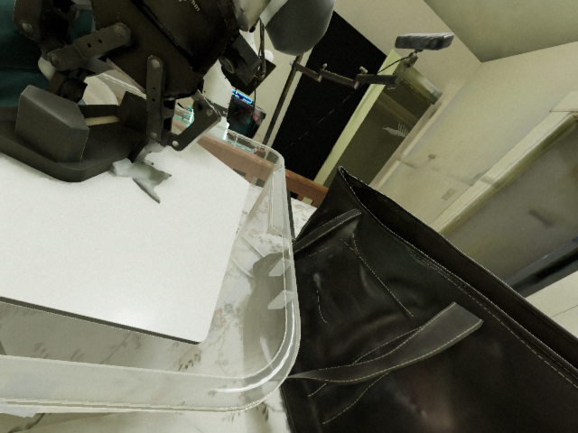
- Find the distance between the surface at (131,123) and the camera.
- 0.196 m
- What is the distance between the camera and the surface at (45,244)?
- 0.103 m
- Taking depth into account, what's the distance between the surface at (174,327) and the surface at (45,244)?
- 0.093 m
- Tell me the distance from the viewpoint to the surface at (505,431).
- 0.160 m
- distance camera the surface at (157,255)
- 0.144 m
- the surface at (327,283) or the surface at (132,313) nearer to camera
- the surface at (132,313)
